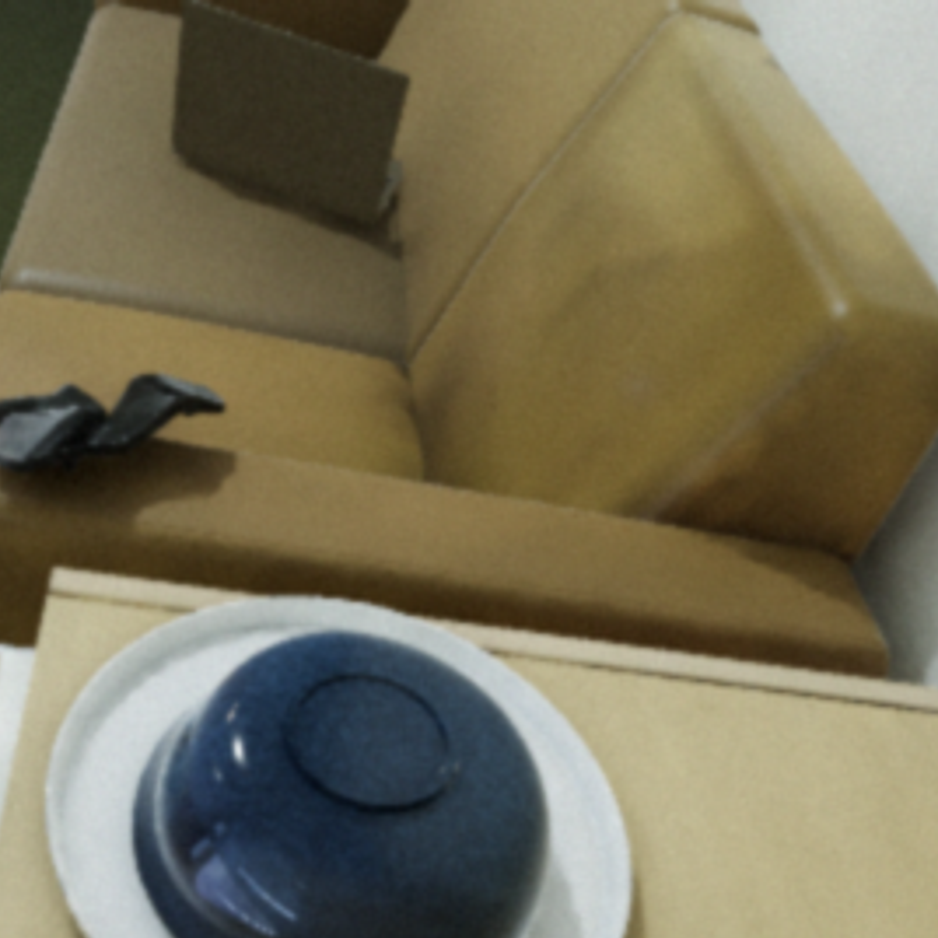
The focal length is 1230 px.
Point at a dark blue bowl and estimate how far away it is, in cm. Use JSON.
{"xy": [288, 799], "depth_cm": 47.8}
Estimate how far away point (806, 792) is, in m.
0.64
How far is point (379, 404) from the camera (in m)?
1.32
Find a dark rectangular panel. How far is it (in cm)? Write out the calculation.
Pixel: (327, 113)
Endpoints: (175, 74), (391, 149)
Span in pixels = √((391 - 175)² + (149 - 74)²) = 229 px
True span ≈ 28.5 cm
Distance from the camera = focal length · true span / span in pixels = 1230 · 28.5 / 229 = 153.1 cm
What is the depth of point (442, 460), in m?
1.22
